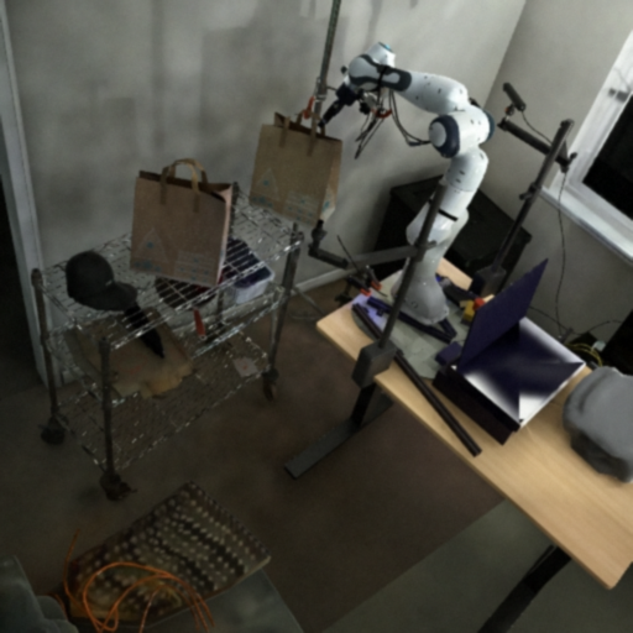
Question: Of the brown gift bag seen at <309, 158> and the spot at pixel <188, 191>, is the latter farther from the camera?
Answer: No.

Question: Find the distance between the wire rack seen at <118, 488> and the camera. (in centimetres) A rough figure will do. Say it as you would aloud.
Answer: Two hundred seventy-four centimetres.

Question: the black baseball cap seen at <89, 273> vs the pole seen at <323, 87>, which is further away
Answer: The pole.

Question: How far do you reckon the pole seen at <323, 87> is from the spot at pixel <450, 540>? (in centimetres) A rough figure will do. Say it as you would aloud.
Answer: One hundred ninety-nine centimetres.

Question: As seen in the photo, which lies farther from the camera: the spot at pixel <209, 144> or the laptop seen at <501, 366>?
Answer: The spot at pixel <209, 144>.

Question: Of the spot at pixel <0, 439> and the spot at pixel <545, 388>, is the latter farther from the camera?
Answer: No.

